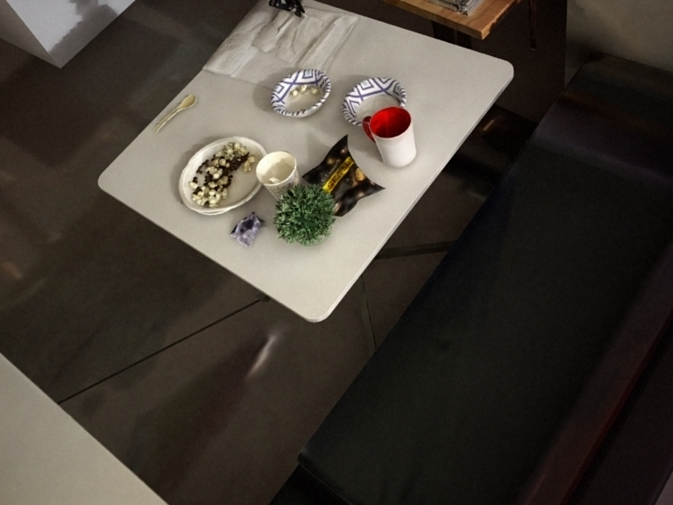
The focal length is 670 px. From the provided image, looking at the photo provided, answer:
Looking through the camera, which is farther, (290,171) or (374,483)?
(290,171)

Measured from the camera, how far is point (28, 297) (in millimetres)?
2552

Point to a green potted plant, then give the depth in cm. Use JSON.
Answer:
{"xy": [301, 208], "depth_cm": 132.4}

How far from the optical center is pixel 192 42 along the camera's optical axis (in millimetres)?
3108

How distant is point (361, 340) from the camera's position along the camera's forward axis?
2100 mm

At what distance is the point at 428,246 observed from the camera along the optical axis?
2120mm

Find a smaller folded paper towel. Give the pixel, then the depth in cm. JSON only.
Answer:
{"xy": [285, 29], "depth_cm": 180.0}

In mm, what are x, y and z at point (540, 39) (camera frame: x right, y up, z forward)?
(777, 814, 2562)

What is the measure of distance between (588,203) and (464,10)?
0.567 metres

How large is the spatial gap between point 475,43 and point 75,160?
1.739 m

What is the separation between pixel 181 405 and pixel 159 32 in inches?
75.07

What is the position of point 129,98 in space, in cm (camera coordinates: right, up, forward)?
(-93.0, 69.0, 301.4)

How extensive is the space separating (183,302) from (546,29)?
170.7 cm

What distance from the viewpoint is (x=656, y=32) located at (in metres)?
1.676

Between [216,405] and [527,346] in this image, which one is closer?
[527,346]

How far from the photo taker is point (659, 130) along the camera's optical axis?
163.5cm

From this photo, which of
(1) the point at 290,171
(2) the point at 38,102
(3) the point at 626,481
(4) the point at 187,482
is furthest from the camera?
(2) the point at 38,102

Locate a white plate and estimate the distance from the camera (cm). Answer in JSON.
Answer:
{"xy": [248, 182], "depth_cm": 155.8}

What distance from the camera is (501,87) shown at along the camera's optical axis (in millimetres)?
1513

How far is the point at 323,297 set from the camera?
4.424 feet
